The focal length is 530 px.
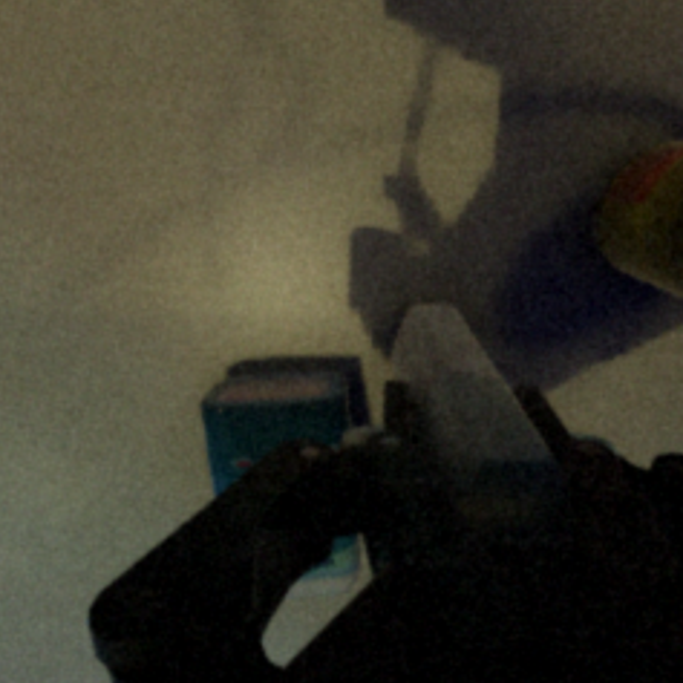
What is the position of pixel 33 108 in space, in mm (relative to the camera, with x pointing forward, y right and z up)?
(207, -108, 81)

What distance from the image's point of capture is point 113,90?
0.666 feet

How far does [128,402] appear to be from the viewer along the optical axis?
24.0cm

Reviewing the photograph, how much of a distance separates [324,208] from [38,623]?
263 millimetres

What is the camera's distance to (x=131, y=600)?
7.6 cm

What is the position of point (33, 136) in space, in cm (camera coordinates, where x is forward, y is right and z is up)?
(21.0, -11.0, 7.2)

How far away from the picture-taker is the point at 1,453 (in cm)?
25.2

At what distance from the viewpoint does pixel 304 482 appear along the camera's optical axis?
10.8 centimetres

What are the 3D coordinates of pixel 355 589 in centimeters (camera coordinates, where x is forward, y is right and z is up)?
(26.5, 0.9, -13.1)

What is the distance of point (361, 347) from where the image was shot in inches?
8.88

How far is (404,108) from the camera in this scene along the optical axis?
19.8cm

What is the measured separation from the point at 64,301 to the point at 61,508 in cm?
10.4

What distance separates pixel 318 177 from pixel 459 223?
0.186 ft

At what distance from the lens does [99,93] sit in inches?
8.02

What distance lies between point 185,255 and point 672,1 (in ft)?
0.642

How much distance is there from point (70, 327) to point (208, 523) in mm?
168

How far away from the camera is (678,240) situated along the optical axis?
5.60 inches

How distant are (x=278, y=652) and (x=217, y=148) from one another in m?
0.253
